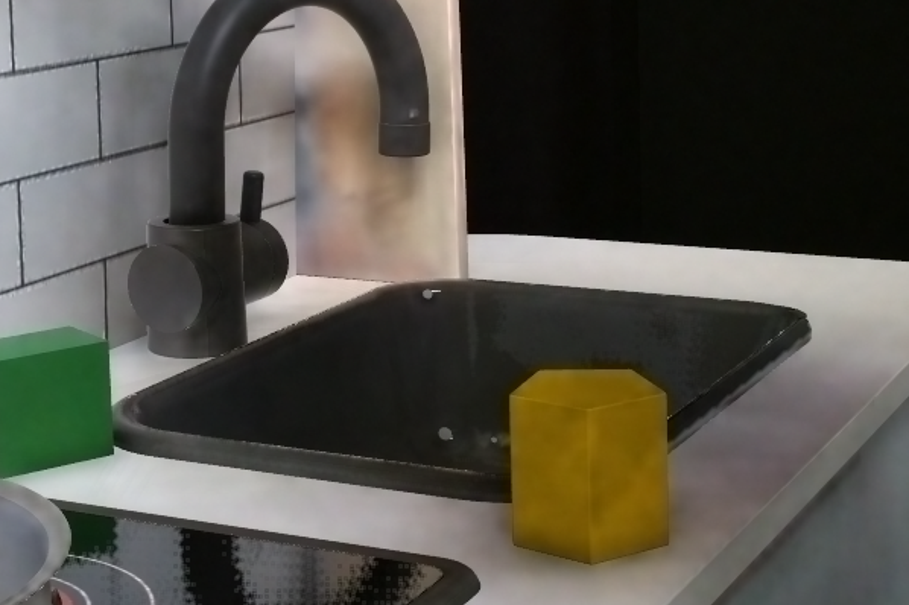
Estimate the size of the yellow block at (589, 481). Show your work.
Actual size ≈ 5.3 cm
Edge pixels: (587, 369), (591, 565)
Size in the image = √((591 − 587)² + (565 − 369)²) = 196 px
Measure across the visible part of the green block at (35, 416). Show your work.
Actual size ≈ 4.4 cm
Edge pixels: (31, 333), (39, 470)
Size in the image = √((39 − 31)² + (470 − 333)²) = 137 px
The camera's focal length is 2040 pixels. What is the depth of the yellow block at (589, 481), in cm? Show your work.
Distance from the camera = focal length × actual size ÷ size in the image = 2040 × 5.3 ÷ 196 = 55.2 cm
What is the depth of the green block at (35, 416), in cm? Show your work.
Distance from the camera = focal length × actual size ÷ size in the image = 2040 × 4.4 ÷ 137 = 65.5 cm
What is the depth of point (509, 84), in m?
2.185
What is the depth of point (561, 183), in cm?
220.5
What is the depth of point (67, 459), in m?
0.618
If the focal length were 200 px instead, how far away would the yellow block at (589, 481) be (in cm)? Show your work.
Distance from the camera = focal length × actual size ÷ size in the image = 200 × 5.3 ÷ 196 = 5.4 cm
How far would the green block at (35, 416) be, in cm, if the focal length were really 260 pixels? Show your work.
Distance from the camera = focal length × actual size ÷ size in the image = 260 × 4.4 ÷ 137 = 8.4 cm
